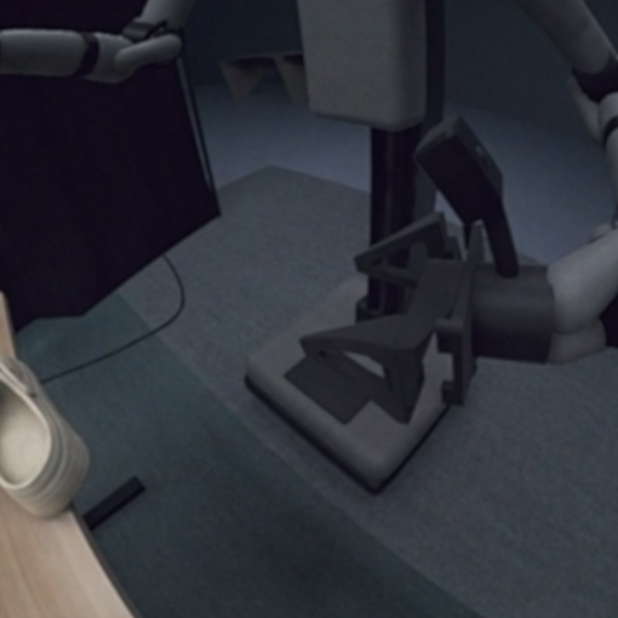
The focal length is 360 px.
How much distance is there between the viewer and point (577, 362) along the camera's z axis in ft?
3.36

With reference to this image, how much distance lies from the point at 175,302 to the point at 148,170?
0.62 metres

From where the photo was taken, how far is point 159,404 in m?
1.02

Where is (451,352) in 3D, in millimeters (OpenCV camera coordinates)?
(68, 20, 162)

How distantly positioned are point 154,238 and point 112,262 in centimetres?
23.7

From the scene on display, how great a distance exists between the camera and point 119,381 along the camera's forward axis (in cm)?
109.6

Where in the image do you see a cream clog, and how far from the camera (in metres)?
(0, 421), 0.257 metres

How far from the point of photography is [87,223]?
126.4 centimetres

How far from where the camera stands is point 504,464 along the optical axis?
813mm

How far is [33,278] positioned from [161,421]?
2.919 ft

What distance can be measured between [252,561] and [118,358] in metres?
0.86

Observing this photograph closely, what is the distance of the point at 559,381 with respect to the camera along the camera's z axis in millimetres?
983

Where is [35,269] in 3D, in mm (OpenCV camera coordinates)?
(-1127, -177, 1178)

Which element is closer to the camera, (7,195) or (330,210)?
(7,195)

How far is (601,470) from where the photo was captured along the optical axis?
736 millimetres

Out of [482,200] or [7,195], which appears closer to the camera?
[482,200]

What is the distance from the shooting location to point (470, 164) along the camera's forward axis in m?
0.13

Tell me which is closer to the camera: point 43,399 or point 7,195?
point 43,399
